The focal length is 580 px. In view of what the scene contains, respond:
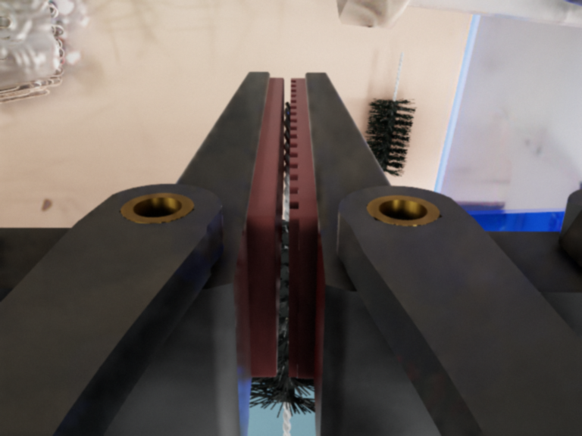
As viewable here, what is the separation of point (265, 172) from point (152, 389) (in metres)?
0.031

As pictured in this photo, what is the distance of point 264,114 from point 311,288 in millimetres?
41

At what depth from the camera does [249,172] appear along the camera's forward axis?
0.070 m

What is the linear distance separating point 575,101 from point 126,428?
0.724 metres

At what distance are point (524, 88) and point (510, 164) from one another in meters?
0.087

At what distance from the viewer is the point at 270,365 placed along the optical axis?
0.068m

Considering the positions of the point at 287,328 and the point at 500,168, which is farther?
the point at 500,168

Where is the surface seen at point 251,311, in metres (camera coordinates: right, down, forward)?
(-0.004, 0.010, 0.065)

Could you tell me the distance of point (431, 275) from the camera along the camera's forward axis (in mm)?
39

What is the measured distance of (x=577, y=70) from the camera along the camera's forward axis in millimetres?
654

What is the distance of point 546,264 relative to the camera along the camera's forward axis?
0.162ft

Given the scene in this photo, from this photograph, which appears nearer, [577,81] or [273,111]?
[273,111]

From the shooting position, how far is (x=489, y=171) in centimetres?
66.3

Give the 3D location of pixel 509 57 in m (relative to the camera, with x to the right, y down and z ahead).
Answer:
(0.230, -0.170, 0.612)

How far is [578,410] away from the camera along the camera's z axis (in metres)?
0.028

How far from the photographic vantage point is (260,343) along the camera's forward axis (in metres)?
0.066

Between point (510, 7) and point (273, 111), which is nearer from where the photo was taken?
point (273, 111)
